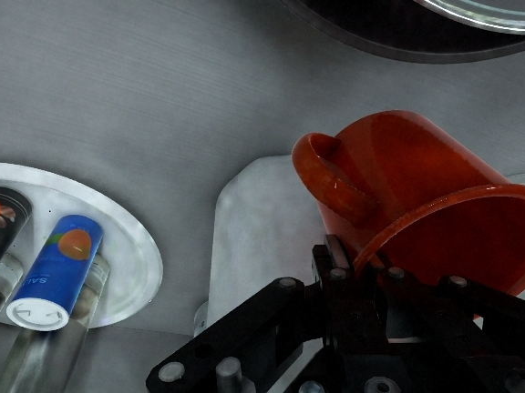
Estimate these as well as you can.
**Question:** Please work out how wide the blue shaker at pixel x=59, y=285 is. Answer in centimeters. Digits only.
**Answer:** 4.1

